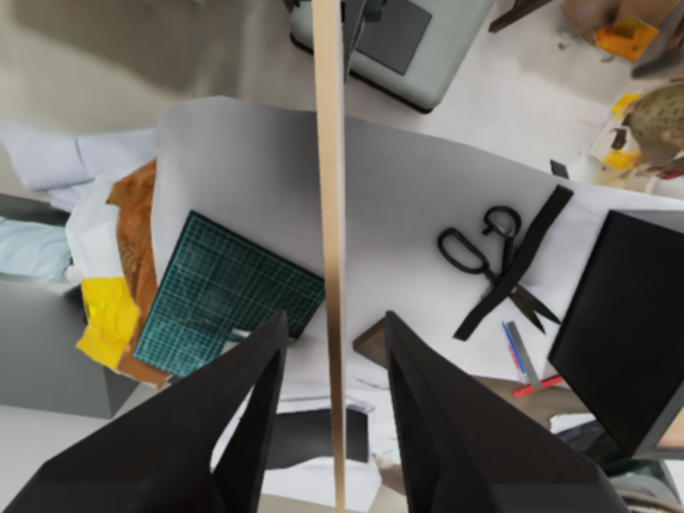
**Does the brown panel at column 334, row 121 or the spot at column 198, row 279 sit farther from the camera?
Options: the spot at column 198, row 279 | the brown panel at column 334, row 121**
the spot at column 198, row 279

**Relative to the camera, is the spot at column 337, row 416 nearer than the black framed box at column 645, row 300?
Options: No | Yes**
Yes

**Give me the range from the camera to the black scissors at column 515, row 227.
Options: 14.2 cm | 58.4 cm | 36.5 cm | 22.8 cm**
36.5 cm

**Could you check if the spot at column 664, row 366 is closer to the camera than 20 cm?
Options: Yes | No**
No

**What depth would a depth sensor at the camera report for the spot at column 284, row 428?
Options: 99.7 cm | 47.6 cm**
47.6 cm

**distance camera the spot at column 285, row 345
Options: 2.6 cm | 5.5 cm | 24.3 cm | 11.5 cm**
11.5 cm

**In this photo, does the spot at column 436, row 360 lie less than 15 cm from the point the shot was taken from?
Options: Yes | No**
Yes

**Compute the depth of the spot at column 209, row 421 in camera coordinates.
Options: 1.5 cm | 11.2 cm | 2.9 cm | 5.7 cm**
5.7 cm

